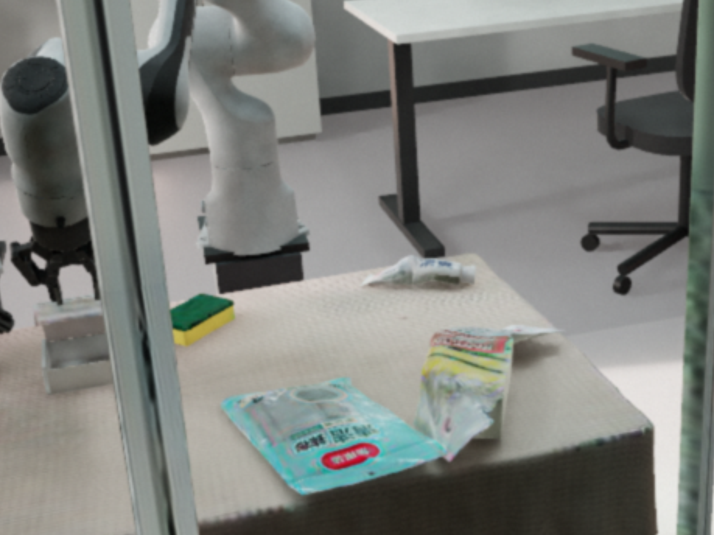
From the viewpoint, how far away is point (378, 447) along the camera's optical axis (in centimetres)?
132.7

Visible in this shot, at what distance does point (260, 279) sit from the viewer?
196.8 centimetres

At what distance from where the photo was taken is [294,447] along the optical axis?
4.425 ft

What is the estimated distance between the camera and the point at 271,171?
6.357 feet

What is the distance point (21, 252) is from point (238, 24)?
56.9cm

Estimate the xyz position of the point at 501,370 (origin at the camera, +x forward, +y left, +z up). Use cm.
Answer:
(137.8, -16.5, -11.8)

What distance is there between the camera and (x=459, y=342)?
1.445 metres

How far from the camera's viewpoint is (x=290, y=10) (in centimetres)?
185.0

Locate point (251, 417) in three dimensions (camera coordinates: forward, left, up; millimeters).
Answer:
(1423, 125, -177)

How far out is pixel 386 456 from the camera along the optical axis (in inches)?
51.33

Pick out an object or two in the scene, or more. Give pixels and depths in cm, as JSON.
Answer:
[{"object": "white tube", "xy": [416, 274], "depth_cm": 177.7}]

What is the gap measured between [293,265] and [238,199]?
140 millimetres

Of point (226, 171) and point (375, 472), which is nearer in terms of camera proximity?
point (375, 472)

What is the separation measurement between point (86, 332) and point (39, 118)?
455 mm

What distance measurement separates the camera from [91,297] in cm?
155.3

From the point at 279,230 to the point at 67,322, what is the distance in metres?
0.470

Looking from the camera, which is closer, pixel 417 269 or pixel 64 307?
pixel 64 307

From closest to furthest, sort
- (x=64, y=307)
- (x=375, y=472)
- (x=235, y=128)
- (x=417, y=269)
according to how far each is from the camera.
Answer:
(x=375, y=472)
(x=64, y=307)
(x=417, y=269)
(x=235, y=128)
